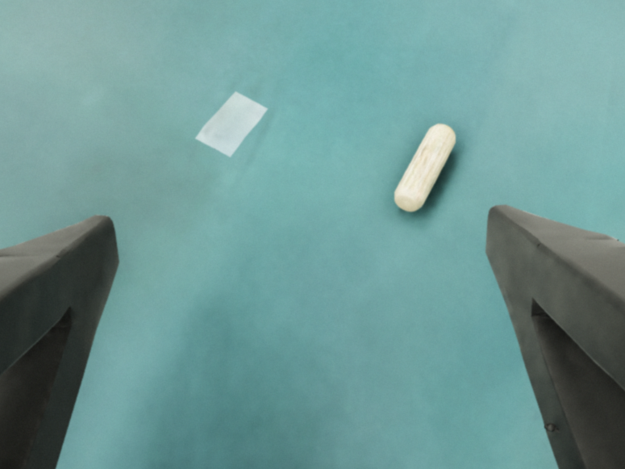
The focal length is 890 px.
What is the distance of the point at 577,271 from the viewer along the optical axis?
0.401 feet

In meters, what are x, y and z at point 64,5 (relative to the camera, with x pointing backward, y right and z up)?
(-0.228, -0.063, 0.058)

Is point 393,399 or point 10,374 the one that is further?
point 393,399

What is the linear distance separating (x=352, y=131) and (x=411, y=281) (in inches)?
1.68

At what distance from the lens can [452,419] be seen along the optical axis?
200mm

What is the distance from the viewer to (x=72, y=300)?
0.483 ft

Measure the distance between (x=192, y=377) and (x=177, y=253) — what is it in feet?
0.097

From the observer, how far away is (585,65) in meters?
0.253

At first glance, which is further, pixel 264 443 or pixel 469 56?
pixel 469 56

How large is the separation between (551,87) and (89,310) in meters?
0.149

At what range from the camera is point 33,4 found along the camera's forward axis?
0.743 feet

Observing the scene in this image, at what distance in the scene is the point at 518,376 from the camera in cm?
20.7

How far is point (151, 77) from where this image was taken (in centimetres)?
22.4

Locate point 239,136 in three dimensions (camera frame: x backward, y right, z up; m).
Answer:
(-0.221, -0.018, 0.024)

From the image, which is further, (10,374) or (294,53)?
(294,53)

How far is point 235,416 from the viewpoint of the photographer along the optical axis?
19.1 cm
